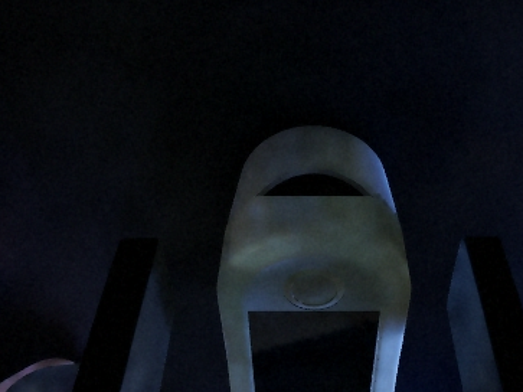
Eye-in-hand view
> Pixel column 245, row 88 vs. pixel column 61, row 296 — which is nearer the gripper?
pixel column 245, row 88
> How far ahead, along the approach direction, is pixel column 394, row 175 from the gripper fingers? I need it in inches. Number only.
0.8
> how far sideways is pixel column 394, row 175 from the tool tip
I need it in inches. Number only. Count right as positive.
0.7
